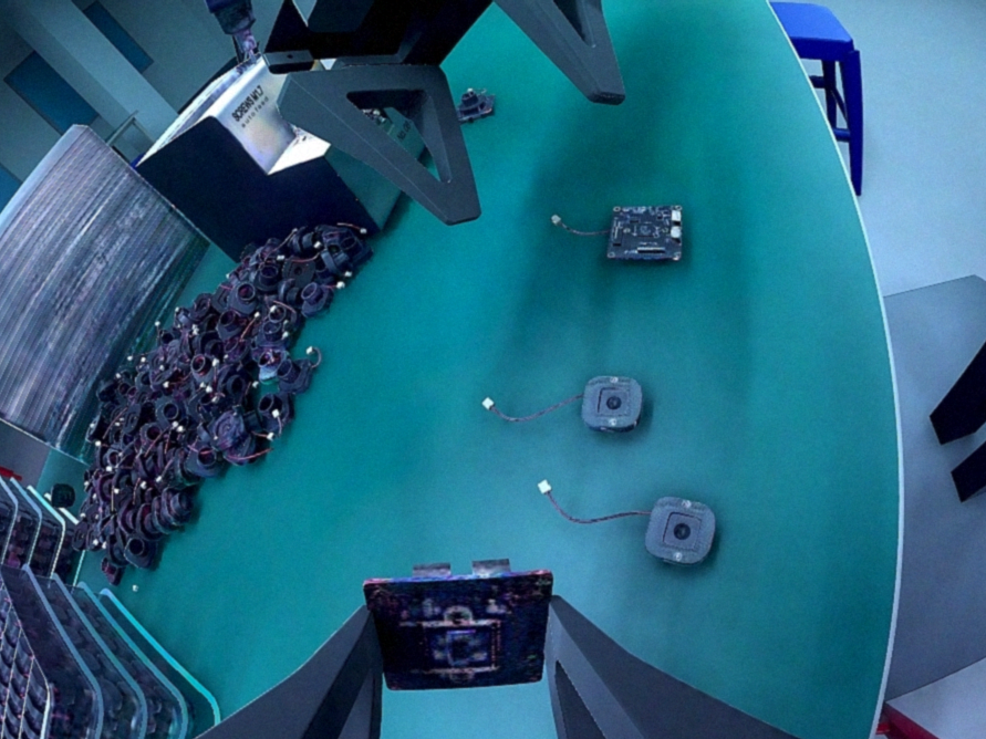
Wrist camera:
(1) Which way, and how far, should the hand shift sideways to be centered on the dark electric screwdriver at (230, 21)? Give it in cm. Reply in plain English.
Solution: Around 15.2 cm left.
(2) What is the distance between the camera and the dark electric screwdriver at (230, 21)? Give it in cm. Reply in plain English.
Solution: It's 23.8 cm away.
(3) In the robot's wrist image, does the tool tip move up or down to aim at the dark electric screwdriver at (230, 21)? Reply in plain English.
Solution: The gripper should go up.
